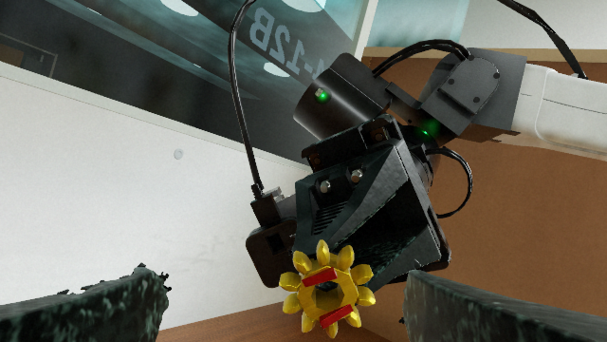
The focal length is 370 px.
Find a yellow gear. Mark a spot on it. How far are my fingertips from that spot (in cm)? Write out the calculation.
Where the fingertips would meet: pixel (286, 290), depth ≈ 9.4 cm
Yellow gear: pixel (322, 303), depth ≈ 15.5 cm
Ahead = object depth − fingertip depth = 15.5 − 9.4 = 6.1 cm
Right of the fingertips ≈ 1.3 cm
Down from the fingertips ≈ 2.5 cm
Distance = √(ahead² + right² + down²) = √(6.1² + 1.3² + 2.5²) = 6.7 cm
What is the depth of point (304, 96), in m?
0.306
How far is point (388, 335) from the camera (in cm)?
99.6
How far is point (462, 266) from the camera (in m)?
0.919
